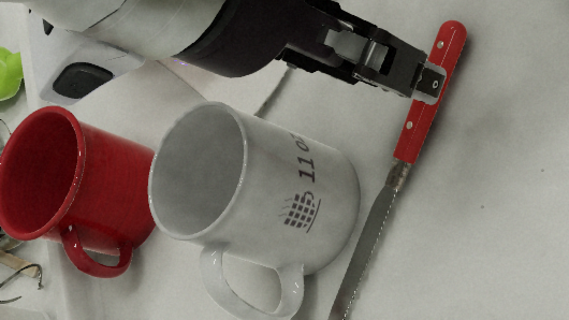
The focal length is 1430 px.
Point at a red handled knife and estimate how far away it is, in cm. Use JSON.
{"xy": [359, 262], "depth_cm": 82.8}
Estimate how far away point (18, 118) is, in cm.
112.4
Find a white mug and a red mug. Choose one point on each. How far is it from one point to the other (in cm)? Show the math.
White mug: at (212, 170), depth ≈ 85.9 cm
Red mug: at (57, 169), depth ≈ 99.5 cm
Difference across the image ≈ 12.0 cm
Depth difference = 99.5 − 85.9 = 13.6 cm
Distance = √(difference across the image² + depth difference²) = √(12.0² + 13.6²) = 18.1 cm
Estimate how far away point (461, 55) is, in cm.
82.3
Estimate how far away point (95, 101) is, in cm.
105.2
